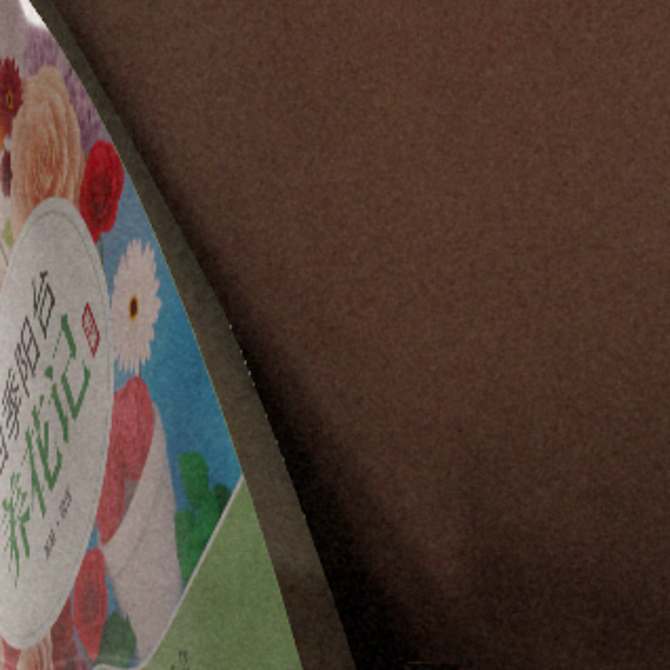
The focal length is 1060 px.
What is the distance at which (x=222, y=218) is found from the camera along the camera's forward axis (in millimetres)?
207

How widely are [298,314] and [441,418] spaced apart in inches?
1.62

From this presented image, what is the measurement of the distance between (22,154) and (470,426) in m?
0.184

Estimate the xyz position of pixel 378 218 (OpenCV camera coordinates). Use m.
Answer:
(0.006, -0.017, 0.163)

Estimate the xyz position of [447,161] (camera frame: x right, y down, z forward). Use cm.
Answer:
(1.5, -2.3, 14.9)

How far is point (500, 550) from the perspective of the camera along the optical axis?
0.144 metres

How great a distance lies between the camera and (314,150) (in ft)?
0.581

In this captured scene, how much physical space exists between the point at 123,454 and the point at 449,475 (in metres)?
0.094

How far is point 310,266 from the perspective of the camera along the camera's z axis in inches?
7.10

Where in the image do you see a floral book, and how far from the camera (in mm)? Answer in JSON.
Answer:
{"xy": [178, 658], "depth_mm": 189}

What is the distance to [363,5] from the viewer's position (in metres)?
0.164

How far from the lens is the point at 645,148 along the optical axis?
0.121 meters

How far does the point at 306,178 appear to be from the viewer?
180 millimetres

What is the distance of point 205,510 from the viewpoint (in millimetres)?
184
